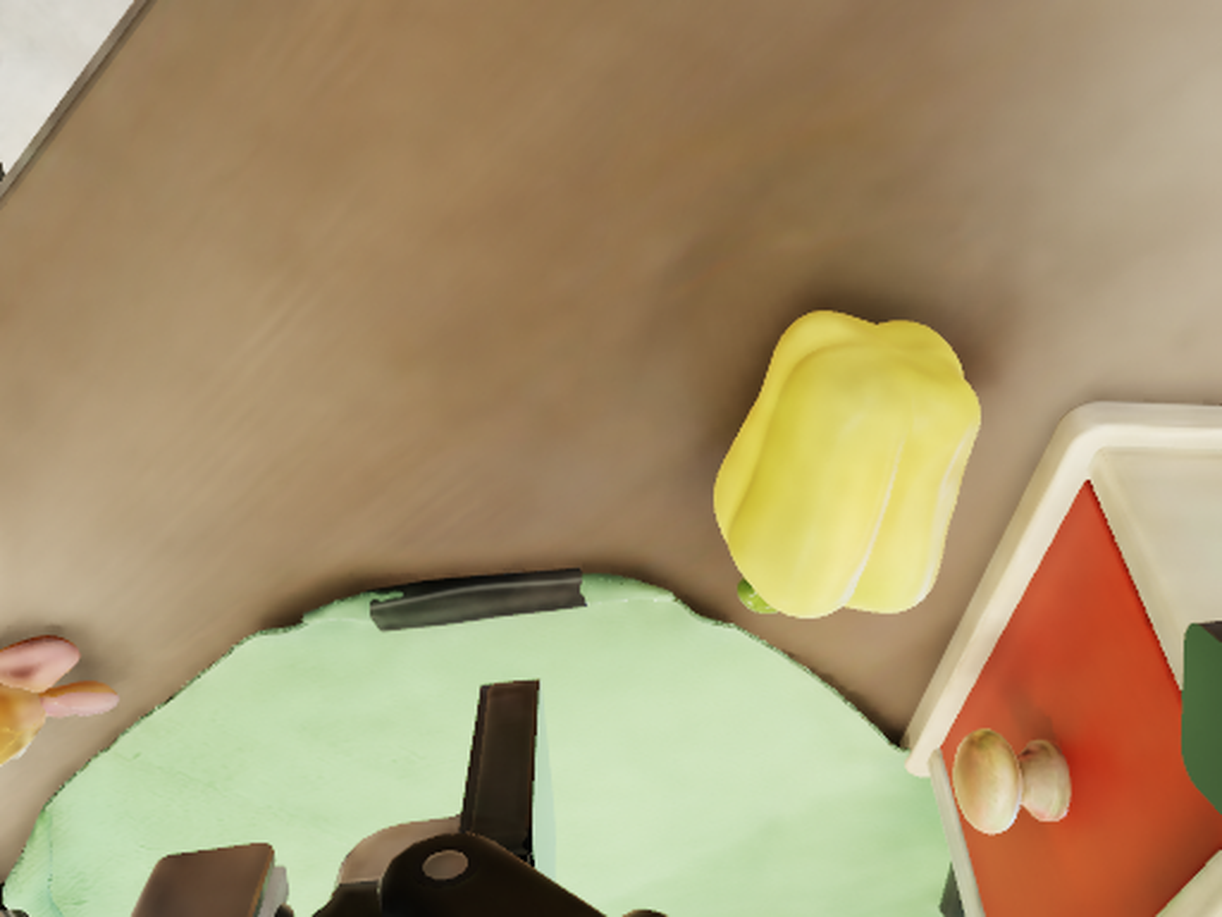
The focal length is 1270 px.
Measured across, the yellow bell pepper comes to 1.8 inches.
In this image, the depth of the wooden box at (1173,502) is roughly 10.6 inches.
The estimated depth of the yellow bell pepper from the camera is 9.6 inches.
